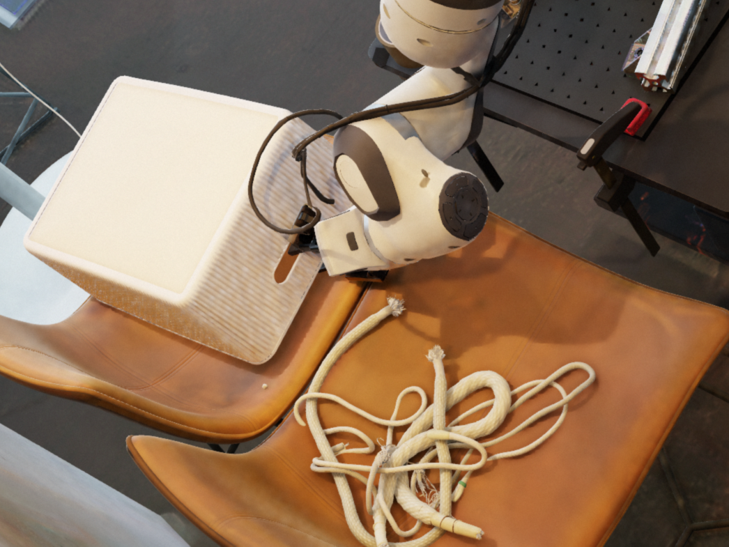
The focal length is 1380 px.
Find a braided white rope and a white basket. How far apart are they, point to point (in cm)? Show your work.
Braided white rope: pixel (396, 308), depth ≈ 167.9 cm
White basket: pixel (156, 147), depth ≈ 177.1 cm
Offset in the image plane ≈ 36.6 cm
Depth offset = 177.1 − 167.9 = 9.2 cm
Total distance = √(offset in the image plane² + depth offset²) = √(36.6² + 9.2²) = 37.7 cm
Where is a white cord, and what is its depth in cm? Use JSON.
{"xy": [580, 388], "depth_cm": 151.8}
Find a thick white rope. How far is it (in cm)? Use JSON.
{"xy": [485, 377], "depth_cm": 159.4}
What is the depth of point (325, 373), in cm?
168.6
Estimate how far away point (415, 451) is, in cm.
158.7
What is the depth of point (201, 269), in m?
1.61
